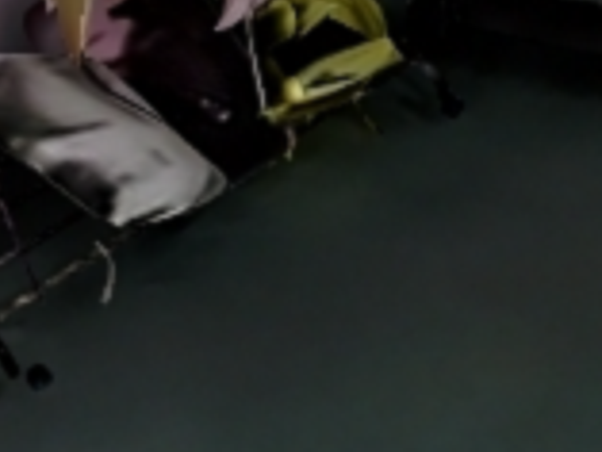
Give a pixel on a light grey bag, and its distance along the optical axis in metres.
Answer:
[21, 101], 1.839 metres

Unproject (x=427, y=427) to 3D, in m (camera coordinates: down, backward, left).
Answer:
(0.344, -1.932, -0.216)

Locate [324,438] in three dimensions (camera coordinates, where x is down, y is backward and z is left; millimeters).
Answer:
(364, -1921, -38)

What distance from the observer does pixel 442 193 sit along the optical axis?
2204 mm

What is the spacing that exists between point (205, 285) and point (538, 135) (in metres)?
0.76

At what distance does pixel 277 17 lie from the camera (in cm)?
210.4

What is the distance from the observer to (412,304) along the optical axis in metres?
2.06

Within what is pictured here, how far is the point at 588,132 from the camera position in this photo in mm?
2287

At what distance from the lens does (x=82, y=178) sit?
180.5 cm

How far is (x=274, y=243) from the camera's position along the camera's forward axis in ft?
7.03

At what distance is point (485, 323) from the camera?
2042mm

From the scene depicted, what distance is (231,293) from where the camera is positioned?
6.824ft
